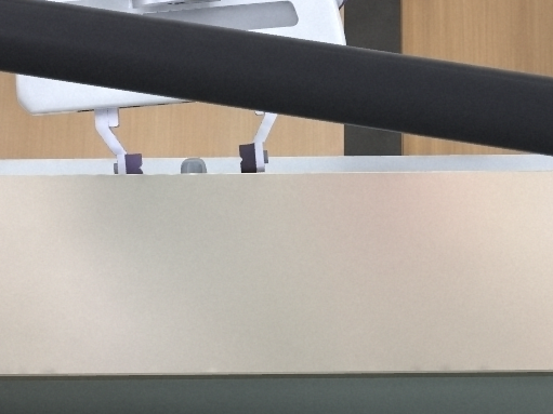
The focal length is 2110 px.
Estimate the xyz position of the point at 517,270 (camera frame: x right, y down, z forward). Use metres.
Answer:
(0.134, 0.036, 1.175)

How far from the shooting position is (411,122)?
22.89 inches

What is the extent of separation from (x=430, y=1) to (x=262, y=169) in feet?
3.160

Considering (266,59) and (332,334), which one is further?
(332,334)

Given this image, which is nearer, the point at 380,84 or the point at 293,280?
the point at 380,84

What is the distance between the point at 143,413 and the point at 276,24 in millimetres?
247

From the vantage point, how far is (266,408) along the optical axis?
4.101ft

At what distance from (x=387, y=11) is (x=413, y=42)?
0.825 metres

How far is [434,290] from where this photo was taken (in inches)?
46.12

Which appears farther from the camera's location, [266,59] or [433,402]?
[433,402]

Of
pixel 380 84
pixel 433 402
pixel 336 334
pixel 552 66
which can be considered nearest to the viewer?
pixel 380 84

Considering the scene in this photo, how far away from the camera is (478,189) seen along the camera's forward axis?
1.192 metres

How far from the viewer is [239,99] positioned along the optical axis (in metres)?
0.586

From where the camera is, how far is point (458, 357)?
1.158 m

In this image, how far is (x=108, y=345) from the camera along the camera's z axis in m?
1.162

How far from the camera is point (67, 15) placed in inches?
23.11

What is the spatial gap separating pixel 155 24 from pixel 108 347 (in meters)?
0.592

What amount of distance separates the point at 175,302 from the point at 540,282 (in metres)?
0.203

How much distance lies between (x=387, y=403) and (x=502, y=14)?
1.022m

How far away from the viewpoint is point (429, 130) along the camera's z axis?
1.912 ft

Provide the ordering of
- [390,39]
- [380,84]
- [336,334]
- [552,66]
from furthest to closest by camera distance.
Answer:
[390,39]
[552,66]
[336,334]
[380,84]

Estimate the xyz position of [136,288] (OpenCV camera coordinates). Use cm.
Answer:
(-7.8, 4.5, 117.3)

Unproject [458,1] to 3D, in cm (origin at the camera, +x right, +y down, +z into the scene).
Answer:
(19.0, -21.5, 220.5)
